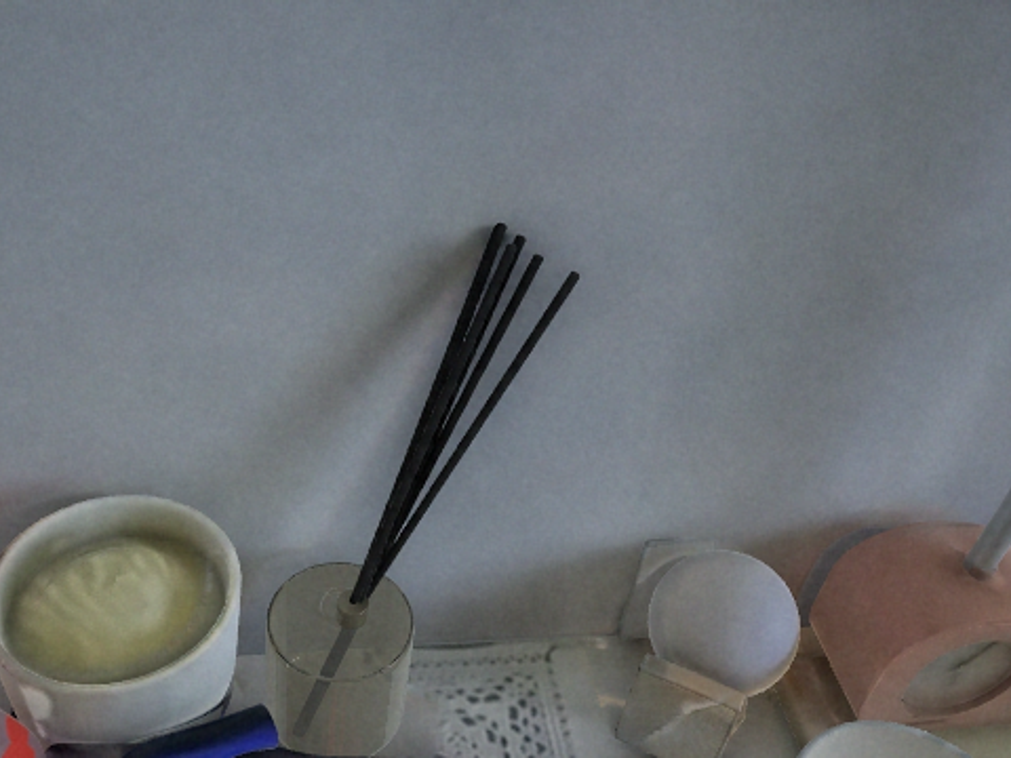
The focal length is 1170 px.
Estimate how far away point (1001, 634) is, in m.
0.51
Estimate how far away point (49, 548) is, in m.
0.46
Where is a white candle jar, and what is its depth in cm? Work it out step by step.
Position in the image: (135, 664)
Edges: (101, 496), (122, 742)
Span in pixels = √((122 − 101)² + (742 − 496)²) = 247 px
Actual span ≈ 9.6 cm
Distance from the camera = focal length × actual span ÷ span in pixels = 1170 × 9.6 ÷ 247 = 45.5 cm
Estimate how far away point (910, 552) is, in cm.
52.7
